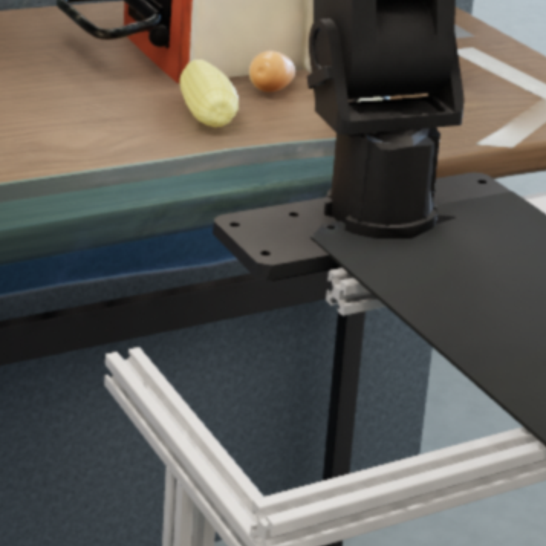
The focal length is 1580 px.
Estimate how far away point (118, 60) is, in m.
1.24
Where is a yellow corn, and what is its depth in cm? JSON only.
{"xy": [196, 89], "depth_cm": 112.4}
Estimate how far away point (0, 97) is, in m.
1.15
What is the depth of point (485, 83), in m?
1.26
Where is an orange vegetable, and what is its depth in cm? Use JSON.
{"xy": [262, 68], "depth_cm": 118.4}
